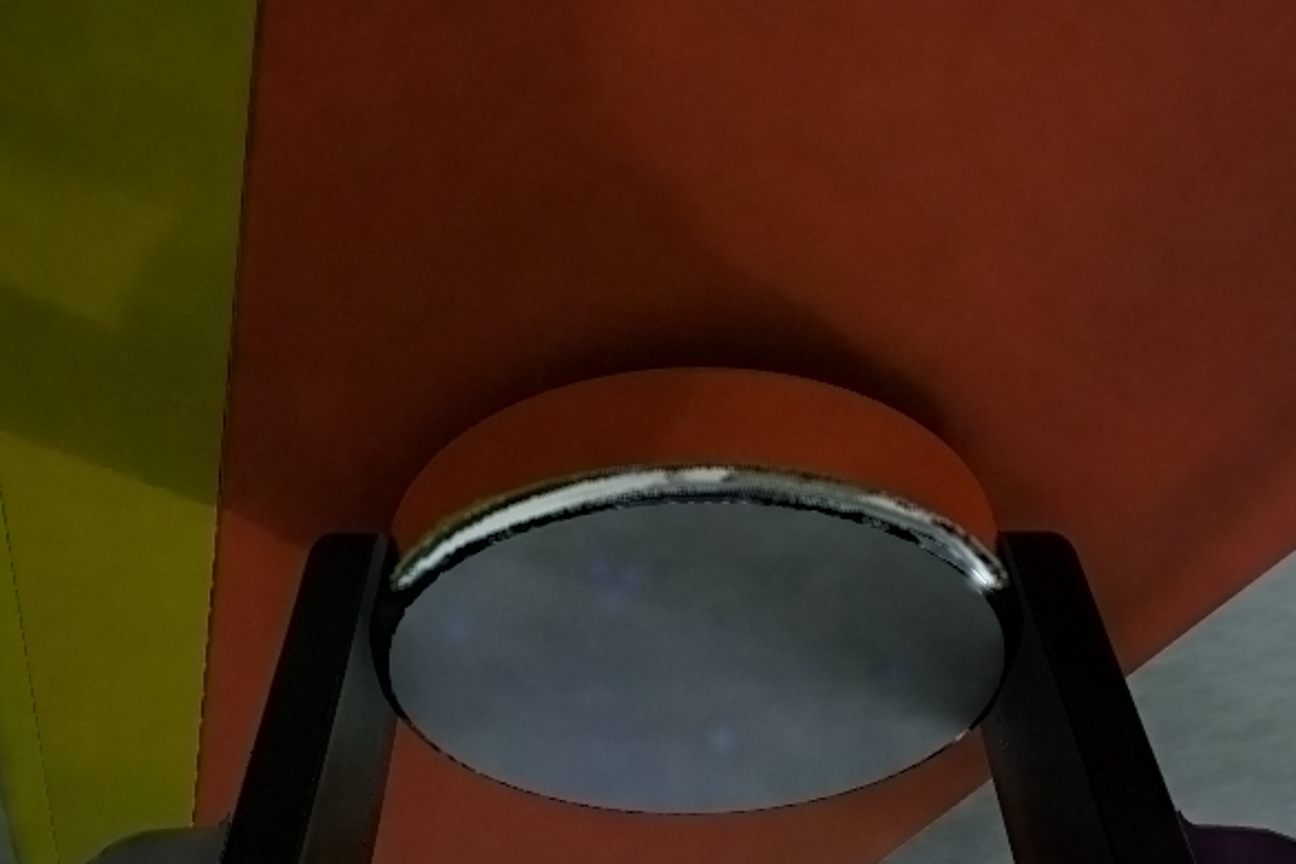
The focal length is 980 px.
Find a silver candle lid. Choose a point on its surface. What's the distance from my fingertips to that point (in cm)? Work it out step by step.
Where the fingertips would meet: pixel (688, 540), depth ≈ 10.9 cm
Silver candle lid: pixel (810, 641), depth ≈ 9.0 cm
Ahead = object depth − fingertip depth = 9.0 − 10.9 = -1.9 cm
Right of the fingertips ≈ 1.0 cm
Down from the fingertips ≈ 0.4 cm
Straight-line distance = √(ahead² + right² + down²) = √((-1.9)² + 1.0² + 0.4²) = 2.2 cm
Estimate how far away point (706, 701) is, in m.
0.097
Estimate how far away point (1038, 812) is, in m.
0.087
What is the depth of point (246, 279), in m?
0.088
